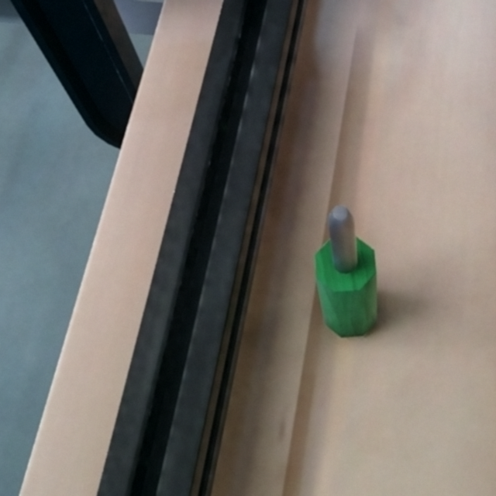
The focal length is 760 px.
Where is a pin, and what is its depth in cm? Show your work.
Pixel: (350, 299)
Endpoints: (315, 273), (376, 269)
Size in pixels = √((376 - 315)² + (273 - 269)²) = 61 px
Real size ≈ 1.3 cm
Depth = focal length · real size / size in pixels = 760 · 1.3 / 61 = 16.2 cm
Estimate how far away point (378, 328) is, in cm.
18.9
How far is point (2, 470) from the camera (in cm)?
98.1
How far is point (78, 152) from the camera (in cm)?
118.3
